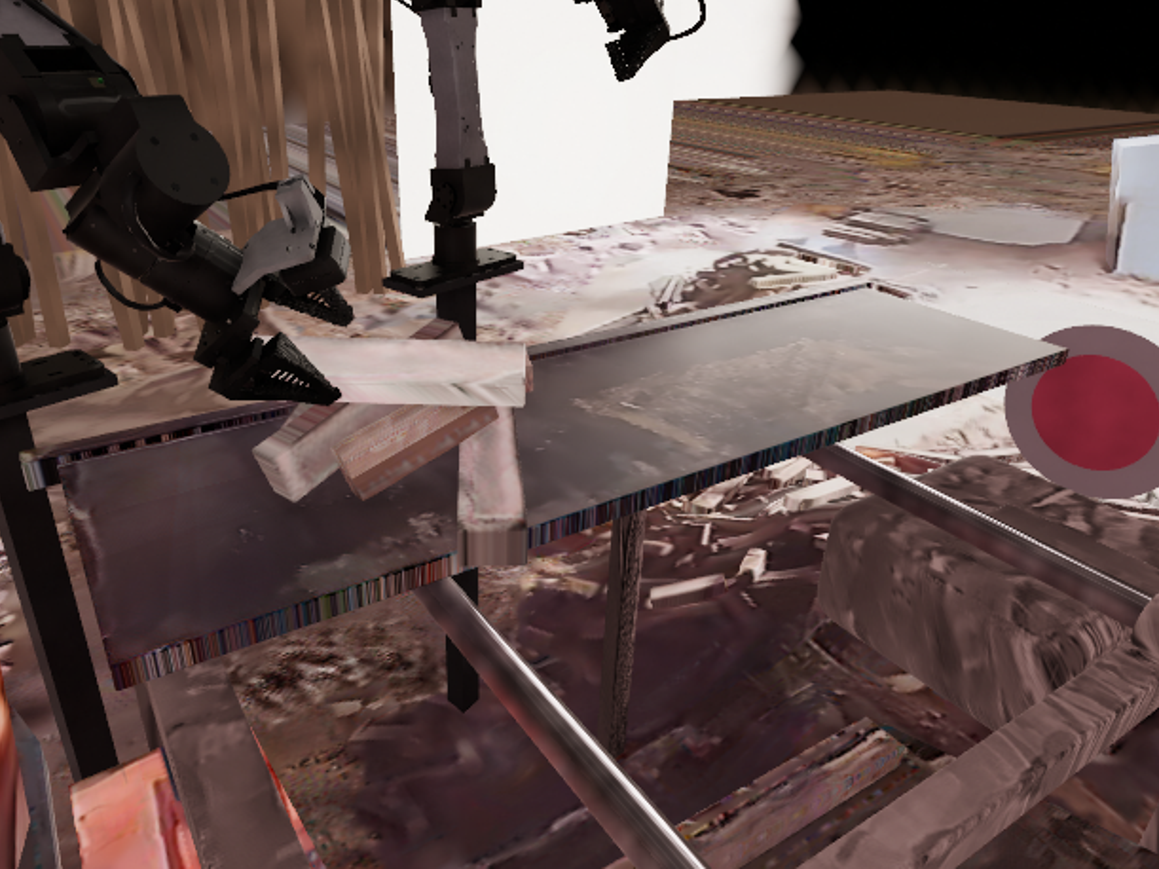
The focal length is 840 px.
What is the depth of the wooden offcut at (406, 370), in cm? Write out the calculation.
Actual size ≈ 5.3 cm
Opposite edges: (406, 403), (407, 339)
Apparent size = √((407 - 406)² + (403 - 339)²) = 64 px
Depth = focal length · actual size / apparent size = 840 · 5.3 / 64 = 69.6 cm
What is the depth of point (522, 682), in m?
0.549
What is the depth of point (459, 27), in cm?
107.4
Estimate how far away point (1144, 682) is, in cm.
61.4
